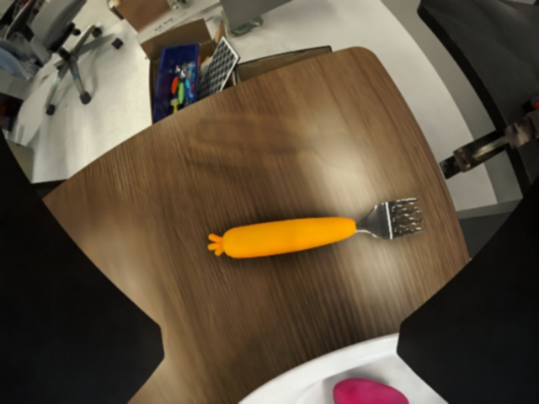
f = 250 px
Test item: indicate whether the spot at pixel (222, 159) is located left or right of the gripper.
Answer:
left
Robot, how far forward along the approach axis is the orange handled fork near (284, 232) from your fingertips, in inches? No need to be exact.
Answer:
4
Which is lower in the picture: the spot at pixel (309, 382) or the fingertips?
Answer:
the spot at pixel (309, 382)
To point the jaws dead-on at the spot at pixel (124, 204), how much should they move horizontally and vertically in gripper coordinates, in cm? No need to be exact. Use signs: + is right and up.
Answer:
-13, 5
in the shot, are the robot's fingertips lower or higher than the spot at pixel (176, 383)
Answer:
higher
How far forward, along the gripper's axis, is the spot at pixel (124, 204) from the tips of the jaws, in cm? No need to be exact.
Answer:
13
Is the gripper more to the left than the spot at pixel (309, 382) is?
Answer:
yes
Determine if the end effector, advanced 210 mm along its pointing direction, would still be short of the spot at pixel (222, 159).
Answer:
no
